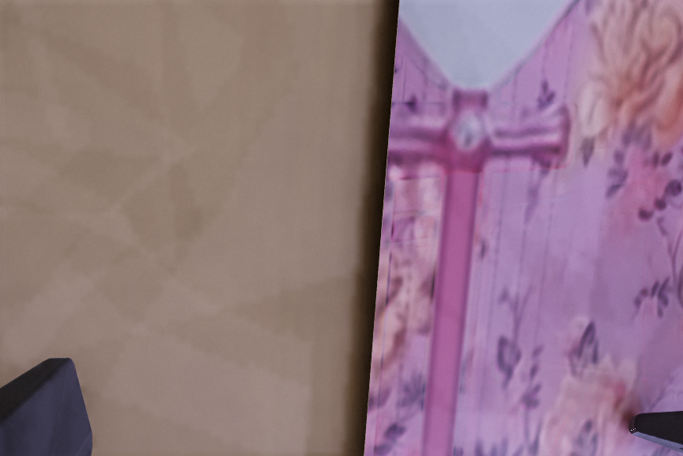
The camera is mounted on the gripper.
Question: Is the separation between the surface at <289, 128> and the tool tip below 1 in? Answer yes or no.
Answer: No.

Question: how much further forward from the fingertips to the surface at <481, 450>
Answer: 8.8 cm or so.

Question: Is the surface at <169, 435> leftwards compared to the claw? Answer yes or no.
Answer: Yes.

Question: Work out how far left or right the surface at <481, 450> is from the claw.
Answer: Looks like 2.3 cm to the right.

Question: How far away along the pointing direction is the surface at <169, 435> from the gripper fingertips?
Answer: The surface at <169, 435> is 5.4 cm ahead.

